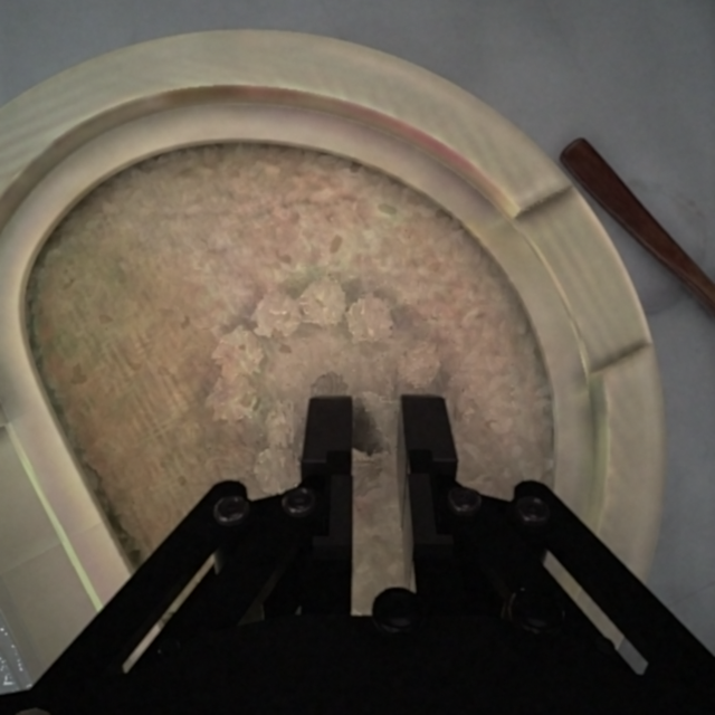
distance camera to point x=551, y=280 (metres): 0.157
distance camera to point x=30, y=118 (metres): 0.149
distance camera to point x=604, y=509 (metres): 0.149
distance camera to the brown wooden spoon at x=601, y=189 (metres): 0.299
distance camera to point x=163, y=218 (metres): 0.162
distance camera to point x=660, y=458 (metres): 0.151
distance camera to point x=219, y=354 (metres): 0.160
